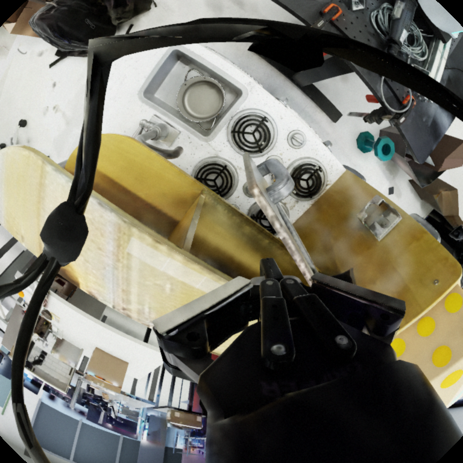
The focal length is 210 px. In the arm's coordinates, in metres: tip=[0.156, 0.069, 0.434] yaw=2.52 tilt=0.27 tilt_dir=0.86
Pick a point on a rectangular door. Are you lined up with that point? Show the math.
Rectangular door: at (295, 248)
Spot straight below the gripper: (244, 155)
Error right in the picture ≈ 0.035 m
Error up in the picture ≈ -0.012 m
Picture right, in the arm's axes = (cos(yaw), sin(yaw)) = (cos(2.52), sin(2.52)) = (-0.813, 0.582)
Picture up, in the arm's axes = (-sin(yaw), cos(yaw)) = (-0.582, -0.813)
Move = error right * picture right + error up * picture up = 0.035 * (-0.813, 0.582) + (-0.012) * (-0.582, -0.813) = (-0.021, 0.030) m
Goal = tip + move = (0.156, 0.069) + (-0.021, 0.030) = (0.135, 0.099) m
Length of the move = sqrt((-0.021)^2 + 0.030^2) = 0.037 m
Lined up (within 0.02 m)? 0.037 >= 0.02, so no
